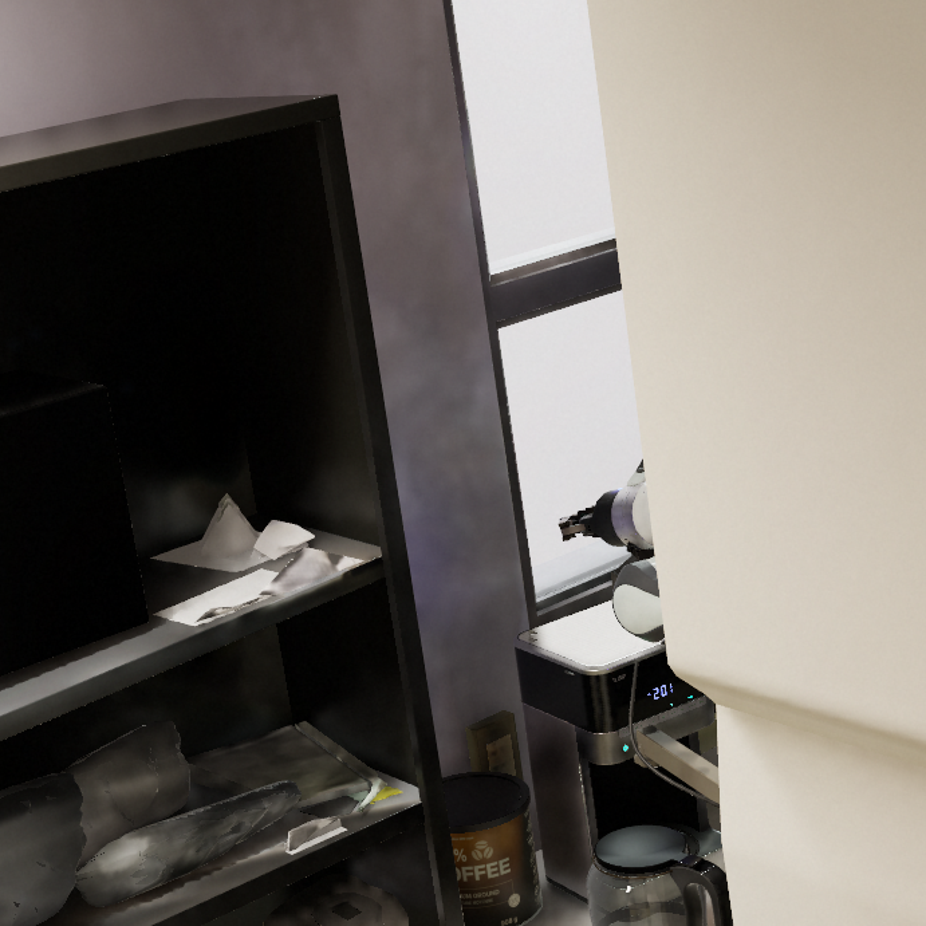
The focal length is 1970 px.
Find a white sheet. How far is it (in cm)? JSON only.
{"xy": [186, 611], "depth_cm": 222.9}
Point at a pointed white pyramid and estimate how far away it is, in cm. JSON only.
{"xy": [231, 544], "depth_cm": 239.9}
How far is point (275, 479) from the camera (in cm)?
249.6
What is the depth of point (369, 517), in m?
2.35
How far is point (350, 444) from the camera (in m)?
2.34
